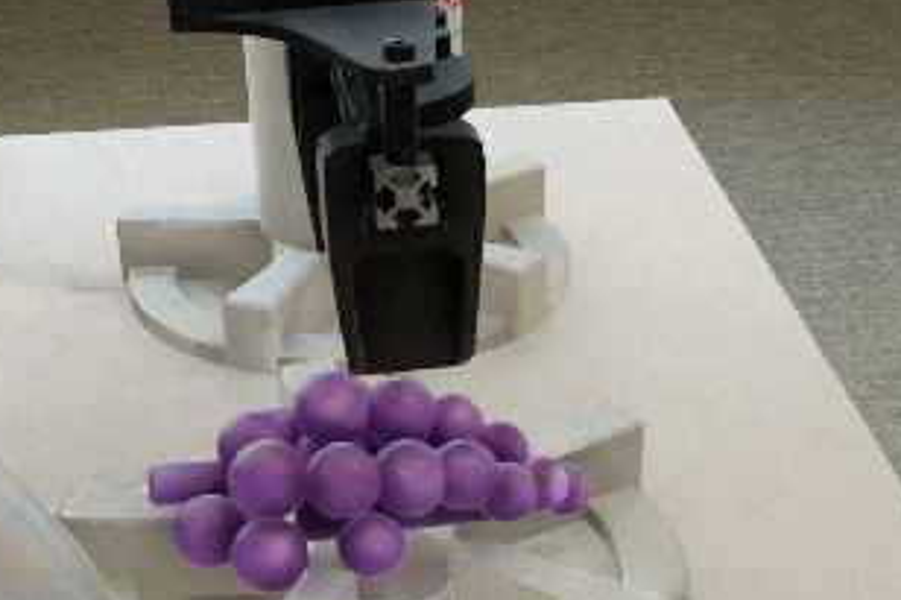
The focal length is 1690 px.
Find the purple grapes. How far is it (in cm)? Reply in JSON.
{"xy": [349, 469], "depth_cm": 33.3}
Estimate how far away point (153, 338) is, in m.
0.481
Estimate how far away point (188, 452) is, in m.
0.424
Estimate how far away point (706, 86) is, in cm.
216.4
